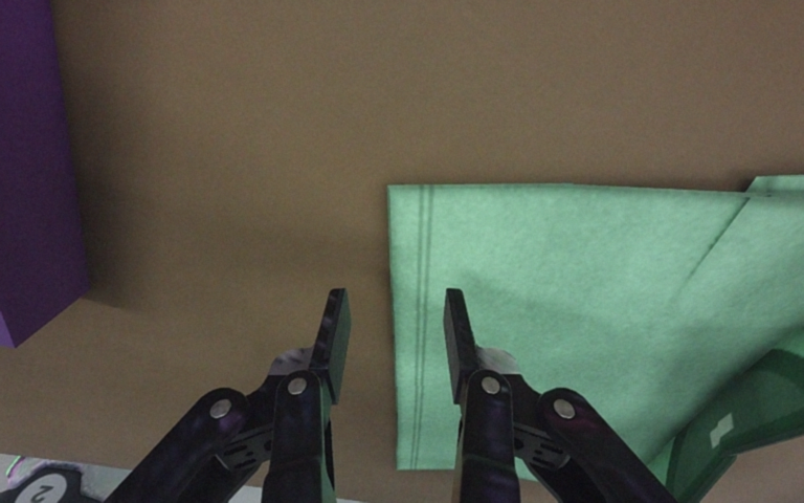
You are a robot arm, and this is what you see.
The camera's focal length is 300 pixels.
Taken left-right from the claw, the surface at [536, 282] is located 7.3 centimetres right.
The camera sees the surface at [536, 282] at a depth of 15.7 centimetres.
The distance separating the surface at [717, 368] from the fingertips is 21.3 centimetres.
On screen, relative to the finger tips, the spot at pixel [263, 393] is lower.
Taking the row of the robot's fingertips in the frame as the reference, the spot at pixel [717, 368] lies below it.
